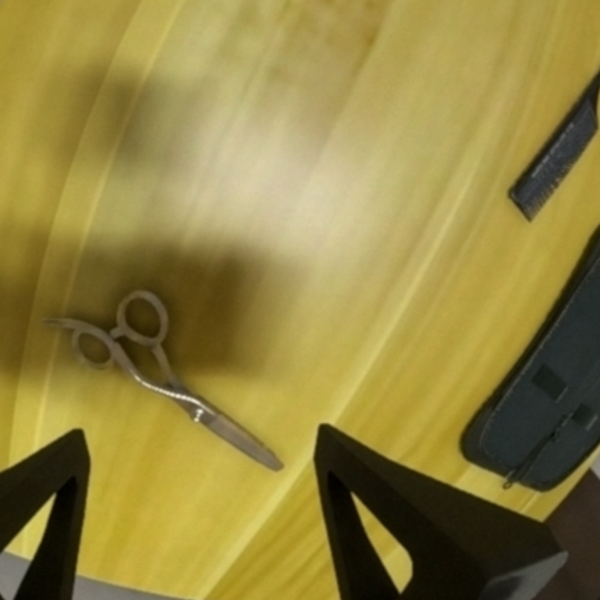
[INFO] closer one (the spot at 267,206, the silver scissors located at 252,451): the spot at 267,206
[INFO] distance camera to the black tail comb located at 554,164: 21.0 centimeters
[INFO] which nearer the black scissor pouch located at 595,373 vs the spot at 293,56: the spot at 293,56
